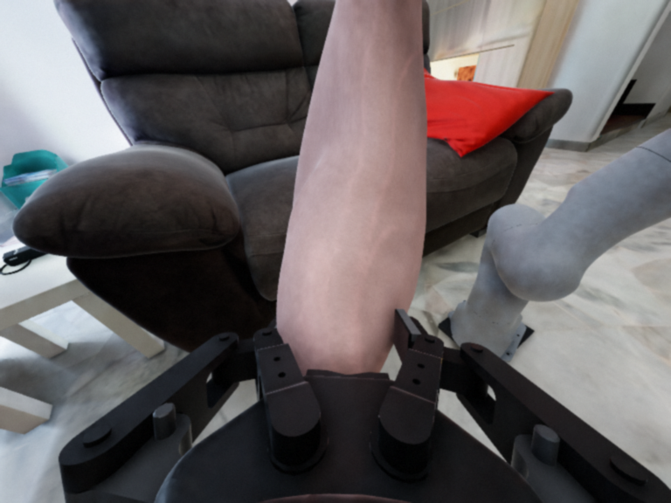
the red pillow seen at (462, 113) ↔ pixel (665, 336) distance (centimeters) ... 87.1
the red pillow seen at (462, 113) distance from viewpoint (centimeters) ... 71.2
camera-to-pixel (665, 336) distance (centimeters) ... 60.3
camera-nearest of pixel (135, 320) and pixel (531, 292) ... pixel (531, 292)
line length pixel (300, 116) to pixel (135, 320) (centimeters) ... 86.8
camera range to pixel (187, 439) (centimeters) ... 6.3
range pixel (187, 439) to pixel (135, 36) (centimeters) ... 101.9
